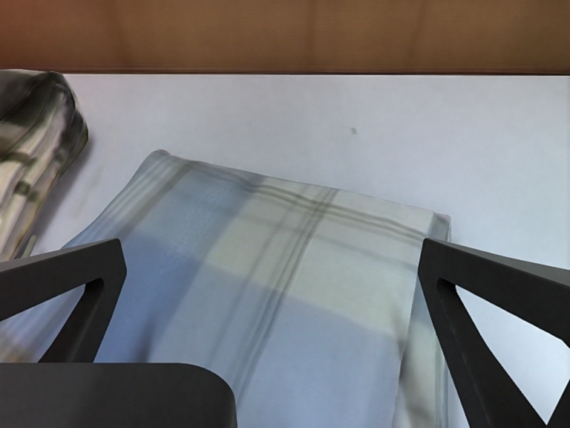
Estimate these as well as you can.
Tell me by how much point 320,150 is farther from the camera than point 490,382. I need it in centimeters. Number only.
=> 19.9
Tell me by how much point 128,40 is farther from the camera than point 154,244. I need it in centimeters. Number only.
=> 16.4
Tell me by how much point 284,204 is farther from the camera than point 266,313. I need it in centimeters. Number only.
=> 4.2
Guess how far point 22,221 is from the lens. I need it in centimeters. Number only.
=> 21.3
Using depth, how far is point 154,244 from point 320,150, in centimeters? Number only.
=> 15.8
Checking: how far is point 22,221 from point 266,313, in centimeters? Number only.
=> 16.4
